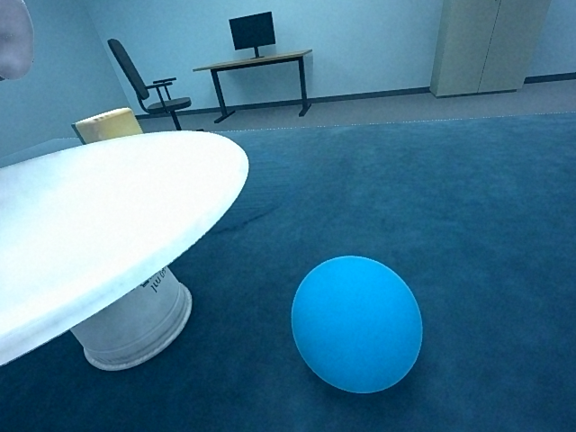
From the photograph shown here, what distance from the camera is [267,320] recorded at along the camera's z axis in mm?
175

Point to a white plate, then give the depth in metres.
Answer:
[103,191], 0.163 metres

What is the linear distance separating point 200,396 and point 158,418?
2.2 cm

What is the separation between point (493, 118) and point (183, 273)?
0.527 m

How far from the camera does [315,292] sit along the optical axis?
0.385ft

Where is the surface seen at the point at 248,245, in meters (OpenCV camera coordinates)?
(-0.037, 0.028, 0.244)

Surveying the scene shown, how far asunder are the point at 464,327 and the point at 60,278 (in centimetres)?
20.3

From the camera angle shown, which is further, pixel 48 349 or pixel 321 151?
pixel 321 151

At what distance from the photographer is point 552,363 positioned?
0.434ft

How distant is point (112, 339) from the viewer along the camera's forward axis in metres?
0.149

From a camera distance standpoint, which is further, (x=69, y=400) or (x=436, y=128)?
(x=436, y=128)

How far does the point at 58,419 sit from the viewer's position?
14.1 centimetres

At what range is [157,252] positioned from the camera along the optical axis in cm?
8.0

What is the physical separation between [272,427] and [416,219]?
7.86 inches

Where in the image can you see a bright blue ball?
(360, 317)

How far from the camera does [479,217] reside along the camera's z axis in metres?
0.232

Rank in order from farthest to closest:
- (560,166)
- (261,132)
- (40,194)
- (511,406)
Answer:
(261,132) > (560,166) > (40,194) > (511,406)

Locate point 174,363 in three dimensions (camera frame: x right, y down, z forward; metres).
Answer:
(-0.070, 0.091, 0.159)

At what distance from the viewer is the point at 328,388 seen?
0.137 m
